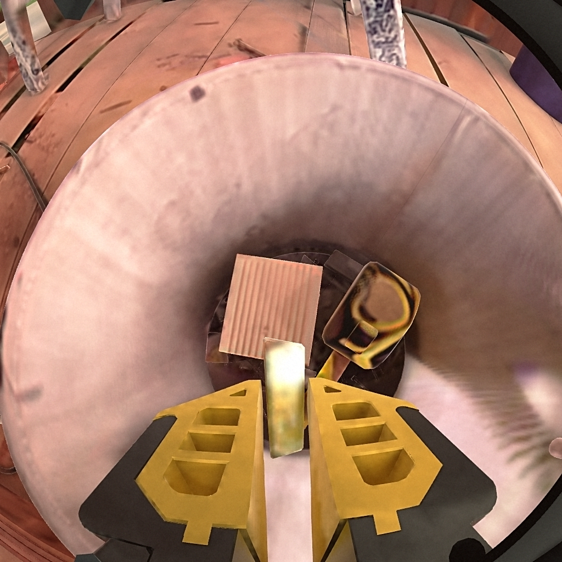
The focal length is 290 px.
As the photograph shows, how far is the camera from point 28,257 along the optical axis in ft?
0.309

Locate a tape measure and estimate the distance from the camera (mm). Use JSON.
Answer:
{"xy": [354, 324], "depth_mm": 203}

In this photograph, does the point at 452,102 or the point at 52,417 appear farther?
the point at 452,102

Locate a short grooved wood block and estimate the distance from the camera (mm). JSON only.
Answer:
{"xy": [252, 299], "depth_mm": 218}

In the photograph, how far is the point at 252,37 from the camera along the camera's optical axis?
483 mm

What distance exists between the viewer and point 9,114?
0.446 metres

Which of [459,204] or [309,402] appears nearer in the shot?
[309,402]

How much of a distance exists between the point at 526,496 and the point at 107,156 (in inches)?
9.77

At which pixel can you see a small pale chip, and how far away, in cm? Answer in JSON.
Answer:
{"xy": [282, 399], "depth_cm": 8.9}

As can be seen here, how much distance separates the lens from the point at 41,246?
9.7 cm

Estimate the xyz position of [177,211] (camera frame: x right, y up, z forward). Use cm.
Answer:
(-6.5, 4.4, 17.1)

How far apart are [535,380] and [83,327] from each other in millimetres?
235

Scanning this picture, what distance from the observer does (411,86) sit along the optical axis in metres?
0.123

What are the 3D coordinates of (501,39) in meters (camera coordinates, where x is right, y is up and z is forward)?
(0.868, 0.950, 0.612)

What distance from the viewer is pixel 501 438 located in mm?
107

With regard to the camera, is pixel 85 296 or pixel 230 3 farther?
pixel 230 3

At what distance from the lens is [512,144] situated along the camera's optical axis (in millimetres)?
110

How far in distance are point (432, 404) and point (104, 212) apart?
0.250 m

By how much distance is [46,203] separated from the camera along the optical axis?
0.337 m

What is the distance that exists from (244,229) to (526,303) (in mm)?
210
